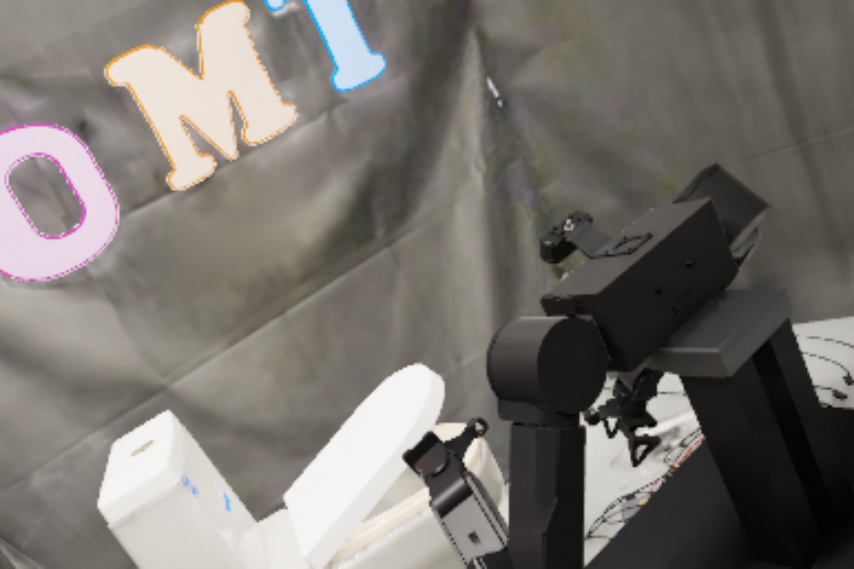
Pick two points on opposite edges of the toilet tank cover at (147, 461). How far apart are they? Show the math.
Actual size ≈ 16.8 cm
Opposite edges: (99, 491), (183, 440)
Apparent size = √((183 - 99)² + (491 - 440)²) = 98 px
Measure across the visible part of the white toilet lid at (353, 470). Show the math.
Actual size ≈ 39.1 cm
Opposite edges: (297, 539), (435, 373)
Apparent size = √((435 - 297)² + (539 - 373)²) = 216 px
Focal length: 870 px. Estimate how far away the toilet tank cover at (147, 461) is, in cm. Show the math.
Depth = focal length × actual size / apparent size = 870 × 16.8 / 98 = 149.1 cm
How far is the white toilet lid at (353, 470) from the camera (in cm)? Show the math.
Depth = focal length × actual size / apparent size = 870 × 39.1 / 216 = 157.5 cm
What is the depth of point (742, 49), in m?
2.114
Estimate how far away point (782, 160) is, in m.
2.212
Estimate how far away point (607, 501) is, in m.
1.999
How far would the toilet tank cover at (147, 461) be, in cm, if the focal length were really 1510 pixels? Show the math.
Depth = focal length × actual size / apparent size = 1510 × 16.8 / 98 = 258.9 cm
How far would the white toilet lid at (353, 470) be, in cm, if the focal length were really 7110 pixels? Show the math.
Depth = focal length × actual size / apparent size = 7110 × 39.1 / 216 = 1287.0 cm
